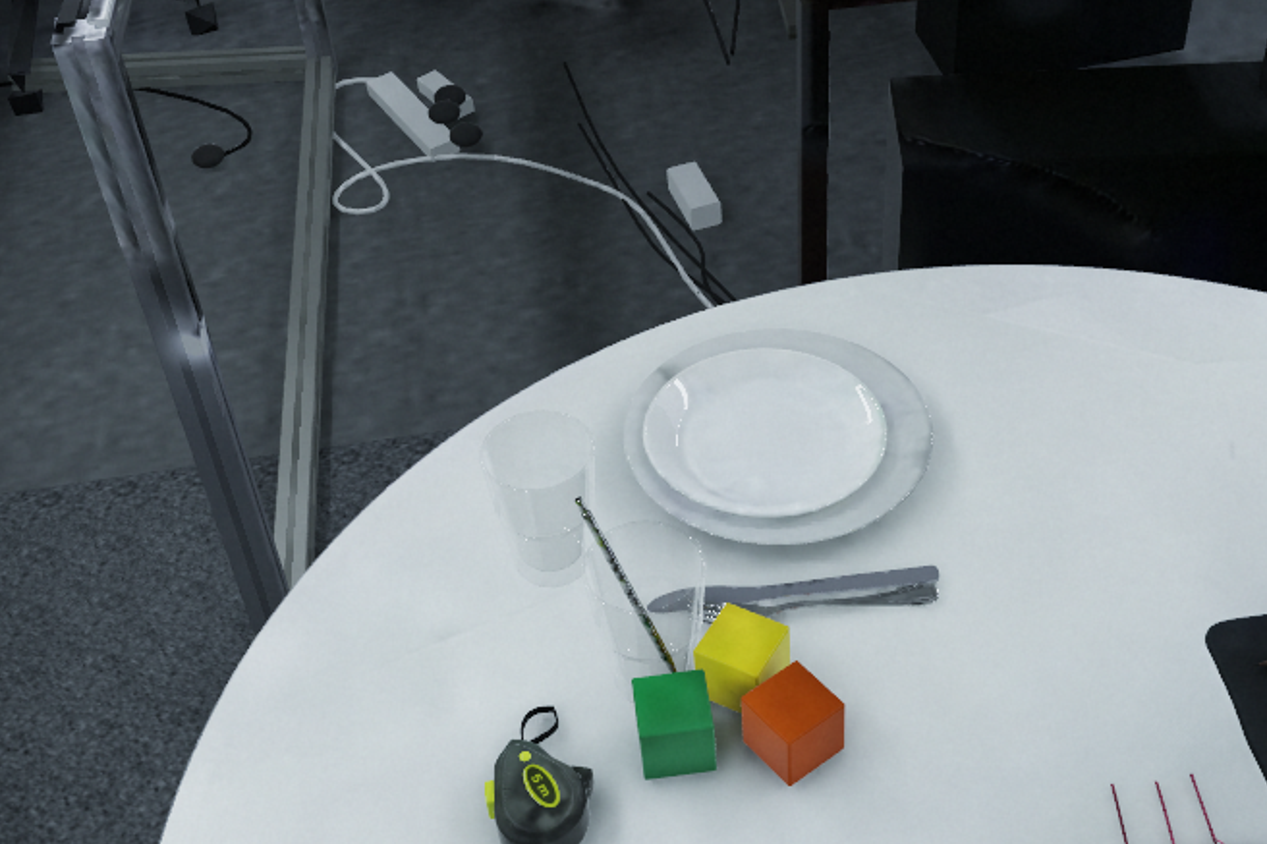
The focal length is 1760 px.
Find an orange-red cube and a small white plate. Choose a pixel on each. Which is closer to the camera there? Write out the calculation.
Orange-red cube: pixel (806, 723), depth ≈ 113.9 cm
Small white plate: pixel (754, 400), depth ≈ 141.1 cm
Compare the depths: 113.9 < 141.1
Answer: orange-red cube
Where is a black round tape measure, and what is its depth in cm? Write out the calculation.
Position in the image: (520, 792)
Edges: (490, 818), (576, 766)
Apparent size = √((576 − 490)² + (818 − 766)²) = 100 px
Physical size ≈ 6.5 cm
Depth = focal length × physical size / apparent size = 1760 × 6.5 / 100 = 114.4 cm
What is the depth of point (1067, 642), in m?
1.237
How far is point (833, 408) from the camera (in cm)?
139.9
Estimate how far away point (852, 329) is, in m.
1.491
